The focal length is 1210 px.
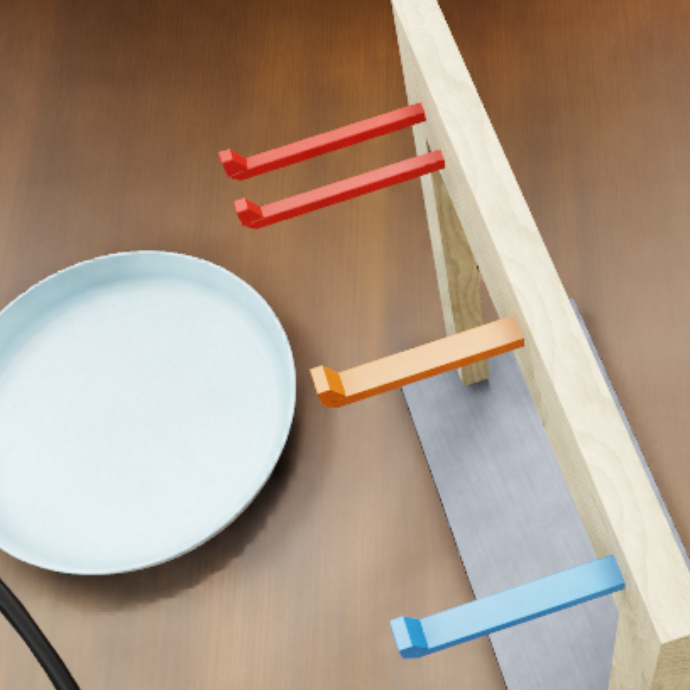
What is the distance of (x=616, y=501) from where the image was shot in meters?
0.318

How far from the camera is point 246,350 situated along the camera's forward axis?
0.653 metres

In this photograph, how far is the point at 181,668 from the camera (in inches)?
22.58

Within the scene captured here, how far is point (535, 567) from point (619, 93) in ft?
0.971

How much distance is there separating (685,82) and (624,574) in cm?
45.4

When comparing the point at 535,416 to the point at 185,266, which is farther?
the point at 185,266

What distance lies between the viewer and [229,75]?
0.758m

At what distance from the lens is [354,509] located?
60.0 centimetres

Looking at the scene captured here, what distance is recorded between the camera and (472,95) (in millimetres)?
394

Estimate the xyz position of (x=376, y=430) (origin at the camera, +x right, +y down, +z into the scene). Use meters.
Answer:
(0.016, 0.044, 0.621)

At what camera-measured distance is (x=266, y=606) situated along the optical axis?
1.911 feet

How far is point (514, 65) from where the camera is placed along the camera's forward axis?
2.384 ft

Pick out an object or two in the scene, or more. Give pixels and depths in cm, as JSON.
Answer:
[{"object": "light blue plate", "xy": [171, 428], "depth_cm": 63.7}]

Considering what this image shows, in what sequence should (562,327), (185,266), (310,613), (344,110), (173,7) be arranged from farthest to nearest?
(173,7) > (344,110) > (185,266) > (310,613) > (562,327)

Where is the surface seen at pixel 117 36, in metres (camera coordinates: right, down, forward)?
(-0.142, -0.193, 0.788)

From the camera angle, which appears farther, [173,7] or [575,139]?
[173,7]

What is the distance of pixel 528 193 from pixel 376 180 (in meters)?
0.281

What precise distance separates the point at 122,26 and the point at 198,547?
1.185 feet
